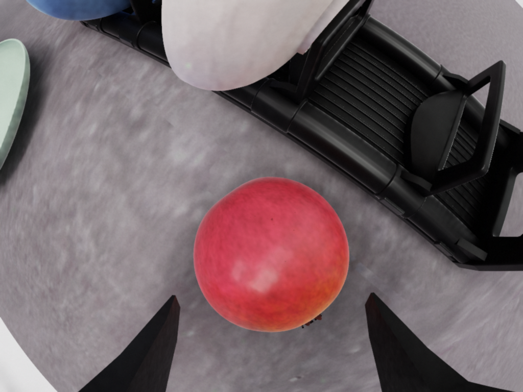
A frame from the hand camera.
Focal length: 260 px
Please find the distance between the point at (16, 87) and the gripper's fingertips. No need to be exact. Use a full sentence.
Answer:
The point at (16, 87) sits 33cm from the gripper's fingertips.
Is the point at (472, 63) positioned less than 70cm from the arm's fingertips?
Answer:
Yes.
Give the horizontal offset in the image from the fingertips to the point at (379, 25). No need to be exact. Use a full sentence.
Answer:
To be in line with the point at (379, 25), the fingertips should slide 9cm right.
What's the z-distance of the point at (379, 25) from the camera? No need to be exact. Use a full sentence.
Answer:
Along the camera's viewing axis, the point at (379, 25) is 16cm out.
